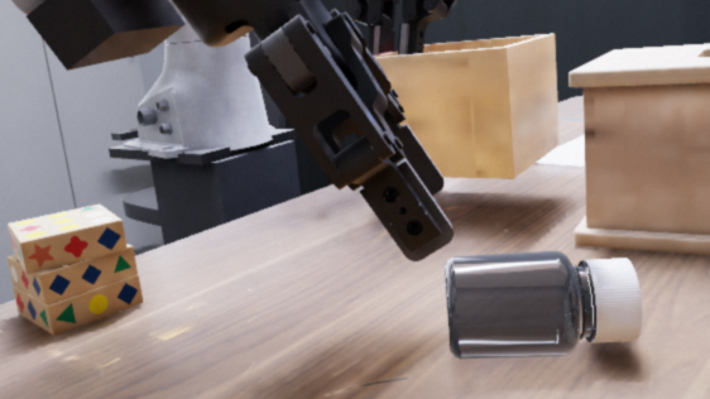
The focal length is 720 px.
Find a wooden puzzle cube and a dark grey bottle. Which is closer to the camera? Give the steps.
Wooden puzzle cube: at (63, 289), depth ≈ 40.5 cm
Dark grey bottle: at (505, 321), depth ≈ 30.4 cm
Compare the depths: 30.4 < 40.5
Closer to the camera: dark grey bottle
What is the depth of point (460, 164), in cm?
50.8
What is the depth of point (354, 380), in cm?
32.2
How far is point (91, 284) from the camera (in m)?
0.416
